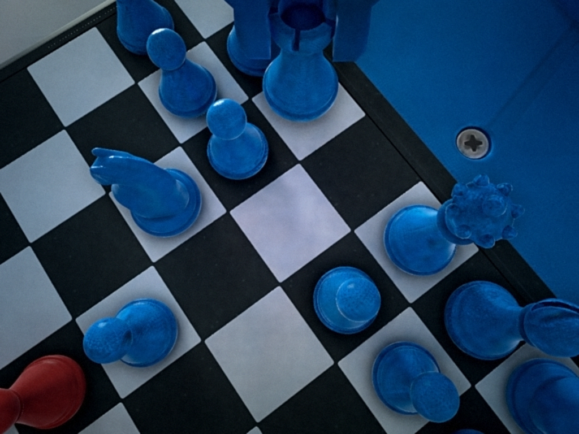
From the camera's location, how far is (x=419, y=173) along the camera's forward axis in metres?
0.10

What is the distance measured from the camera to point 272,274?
90mm

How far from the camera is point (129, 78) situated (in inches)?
3.98

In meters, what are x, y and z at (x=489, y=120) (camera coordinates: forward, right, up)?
(0.104, 0.055, 0.026)

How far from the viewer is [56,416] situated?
79 millimetres

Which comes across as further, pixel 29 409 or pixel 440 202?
pixel 440 202

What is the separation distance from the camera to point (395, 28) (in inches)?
4.36

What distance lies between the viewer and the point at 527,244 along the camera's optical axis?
97mm

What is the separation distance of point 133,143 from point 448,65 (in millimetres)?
89

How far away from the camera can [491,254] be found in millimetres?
91

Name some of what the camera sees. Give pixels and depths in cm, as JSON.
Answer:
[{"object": "blue knight", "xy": [174, 192], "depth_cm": 7.9}, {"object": "blue pawn", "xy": [141, 346], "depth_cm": 7.7}, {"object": "blue bishop", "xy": [495, 311], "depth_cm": 7.5}]

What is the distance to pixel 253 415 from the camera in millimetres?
84

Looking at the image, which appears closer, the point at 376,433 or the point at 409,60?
the point at 376,433

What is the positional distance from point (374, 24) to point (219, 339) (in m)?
0.10

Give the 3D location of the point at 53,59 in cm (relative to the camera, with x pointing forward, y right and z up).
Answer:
(10.3, -6.4, 4.2)

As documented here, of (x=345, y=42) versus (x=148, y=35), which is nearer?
(x=345, y=42)

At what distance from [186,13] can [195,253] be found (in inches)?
2.62

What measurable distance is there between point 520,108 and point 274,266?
81 millimetres
